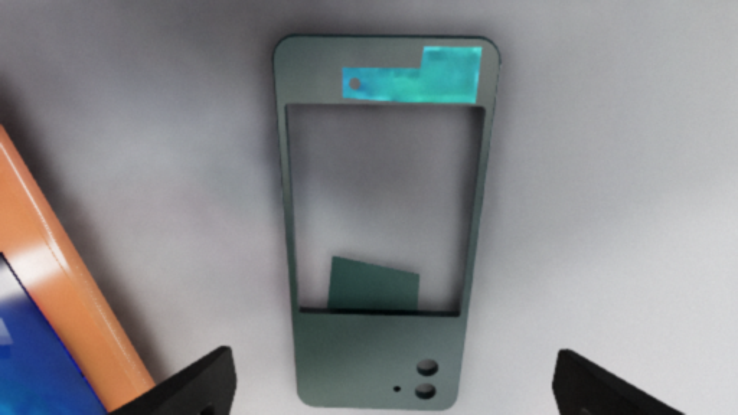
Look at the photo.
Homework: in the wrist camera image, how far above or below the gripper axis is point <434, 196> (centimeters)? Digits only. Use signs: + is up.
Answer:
3.0
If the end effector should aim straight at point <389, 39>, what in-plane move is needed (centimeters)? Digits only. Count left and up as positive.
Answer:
(0.2, 8.5)
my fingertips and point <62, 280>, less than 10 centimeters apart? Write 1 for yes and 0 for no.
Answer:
0
